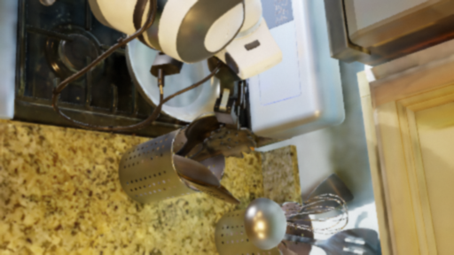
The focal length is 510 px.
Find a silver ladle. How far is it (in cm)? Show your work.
Location: (260, 211)
Edges: (265, 198), (265, 249)
Span in the image = 249 - 198 = 51 px
Physical span ~ 8.9 cm
Distance = focal length * physical span / span in the image = 510 * 8.9 / 51 = 89.0 cm
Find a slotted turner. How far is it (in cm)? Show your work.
Location: (339, 242)
Edges: (290, 241), (377, 241)
Span in the image = 377 - 290 = 87 px
Physical span ~ 17.3 cm
Distance = focal length * physical span / span in the image = 510 * 17.3 / 87 = 101.4 cm
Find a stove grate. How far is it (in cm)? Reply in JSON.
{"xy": [24, 9], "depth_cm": 90.2}
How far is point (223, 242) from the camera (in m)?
1.075
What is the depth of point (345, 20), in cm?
65.7
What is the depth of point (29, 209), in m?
0.852
